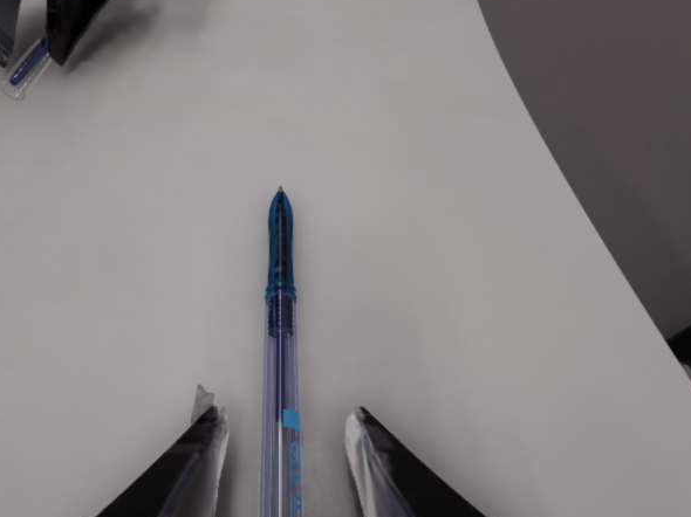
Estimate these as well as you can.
pixel (368, 269) depth (from camera): 144 millimetres
est. distance pixel (627, 453) to pixel (281, 22): 290 millimetres
depth reading for pixel (492, 26): 1007 millimetres
pixel (342, 85)-pixel (104, 515) closer to camera: Pixel (104, 515)
range to pixel (9, 52): 204 millimetres
3D distance between pixel (104, 515) and pixel (342, 85): 221 millimetres
pixel (281, 22) depth estimate: 274 millimetres
camera depth of pixel (627, 453): 115 millimetres
